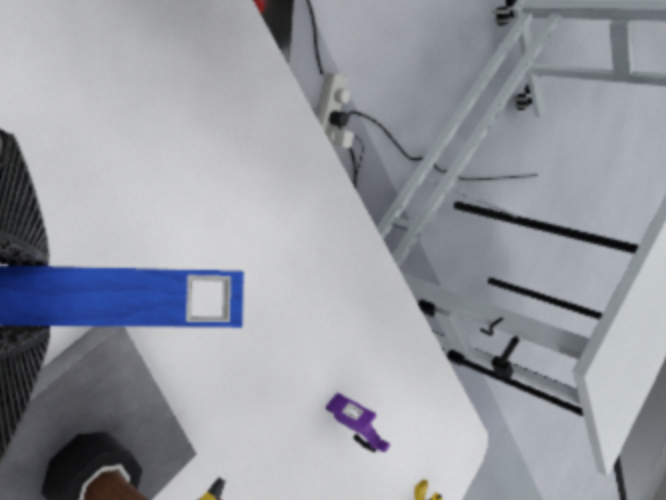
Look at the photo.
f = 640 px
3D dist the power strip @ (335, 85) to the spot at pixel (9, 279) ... 1466 mm
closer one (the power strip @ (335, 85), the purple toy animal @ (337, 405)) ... the purple toy animal
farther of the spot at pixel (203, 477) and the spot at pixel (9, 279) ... the spot at pixel (203, 477)
